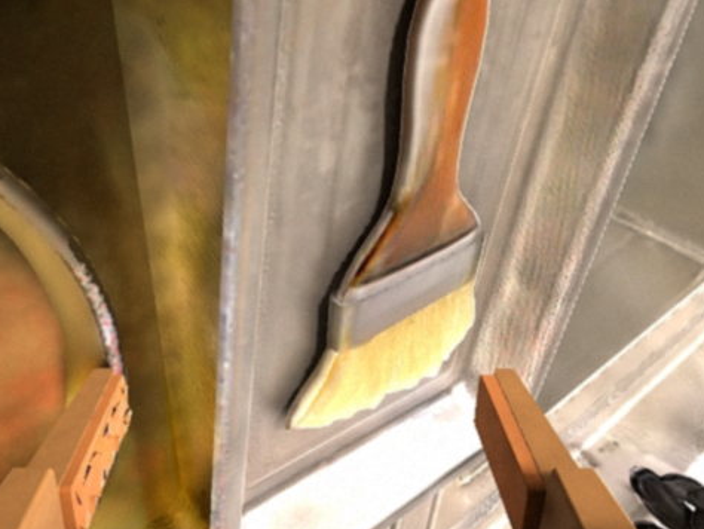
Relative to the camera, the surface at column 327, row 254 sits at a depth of 234 millimeters.
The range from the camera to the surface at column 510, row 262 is 326 millimeters.
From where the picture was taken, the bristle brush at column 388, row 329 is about 261 millimeters away.
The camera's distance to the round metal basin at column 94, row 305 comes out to 286 millimeters.
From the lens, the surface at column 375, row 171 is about 231 millimeters away.
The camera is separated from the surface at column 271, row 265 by 215 millimeters.
